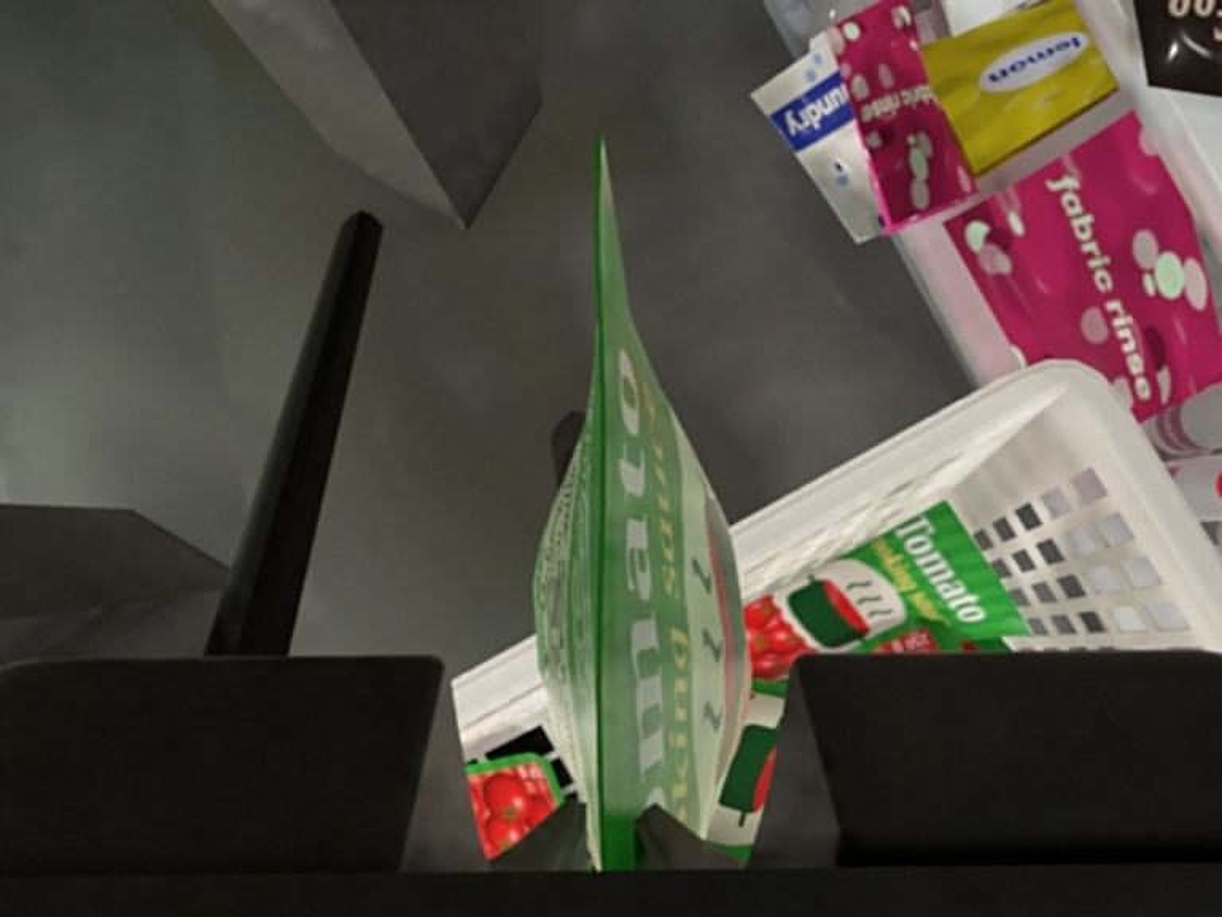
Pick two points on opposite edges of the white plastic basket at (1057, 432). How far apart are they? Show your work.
Real size ≈ 15.0 cm
Edge pixels: (773, 503), (1189, 506)
Size in pixels = sqrt((1189 - 773)^2 + (506 - 503)^2) = 416 px
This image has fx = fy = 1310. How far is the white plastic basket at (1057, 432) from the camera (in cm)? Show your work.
Distance = focal length * real size / size in pixels = 1310 * 15.0 / 416 = 47.2 cm
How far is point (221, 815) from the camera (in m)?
0.046
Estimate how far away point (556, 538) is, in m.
0.214
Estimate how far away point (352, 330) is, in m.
1.098
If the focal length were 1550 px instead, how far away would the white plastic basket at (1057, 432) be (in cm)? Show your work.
Distance = focal length * real size / size in pixels = 1550 * 15.0 / 416 = 55.9 cm
